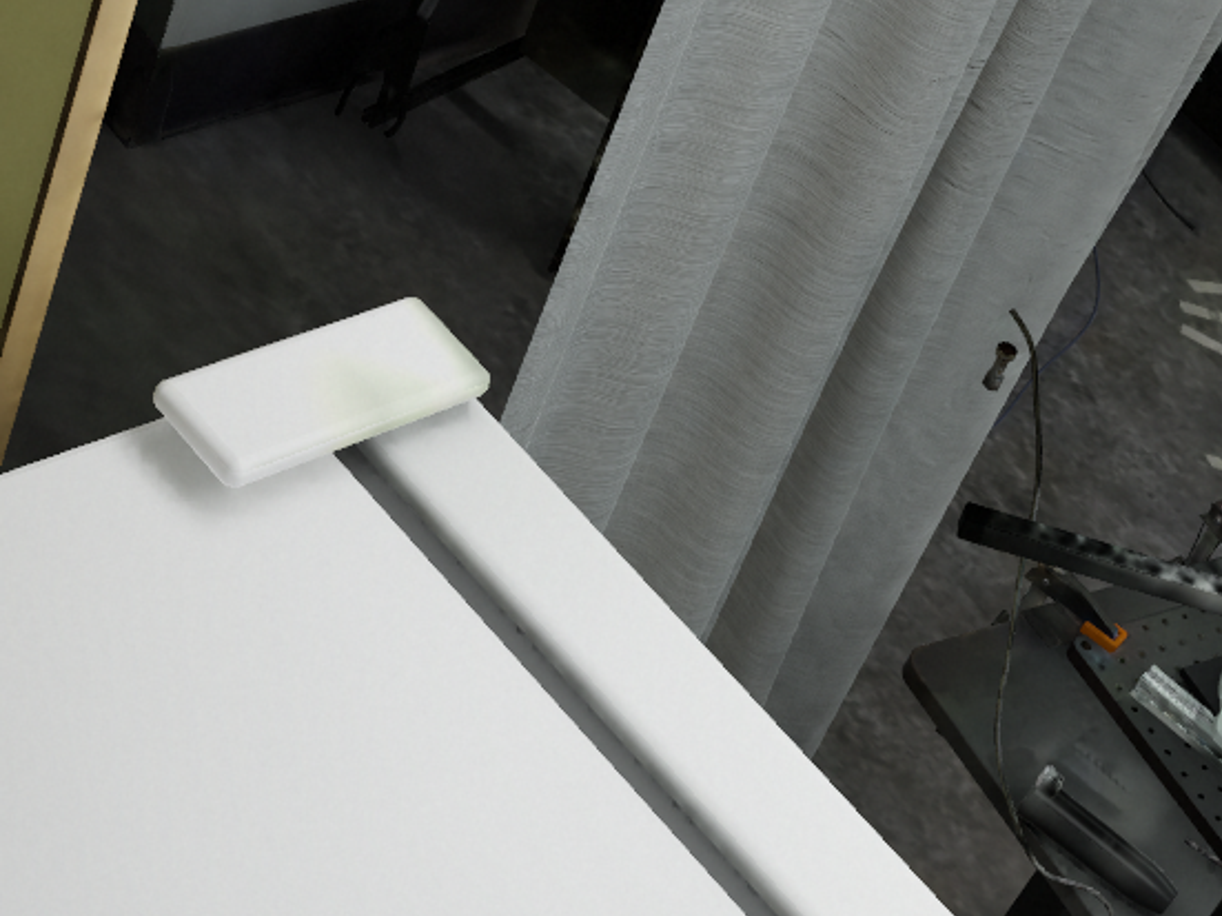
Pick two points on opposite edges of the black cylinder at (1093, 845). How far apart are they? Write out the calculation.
True size ≈ 15.2 cm
Edges: (1032, 787), (1164, 913)
Size in pixels = √((1164 - 1032)² + (913 - 787)²) = 182 px
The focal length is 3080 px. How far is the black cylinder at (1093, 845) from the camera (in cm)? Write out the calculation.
Distance from the camera = focal length · true size / size in pixels = 3080 · 15.2 / 182 = 257.2 cm
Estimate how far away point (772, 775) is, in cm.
129.1
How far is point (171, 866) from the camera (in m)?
1.15
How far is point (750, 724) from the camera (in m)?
1.31
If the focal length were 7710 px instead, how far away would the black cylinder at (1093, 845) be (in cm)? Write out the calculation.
Distance from the camera = focal length · true size / size in pixels = 7710 · 15.2 / 182 = 643.9 cm
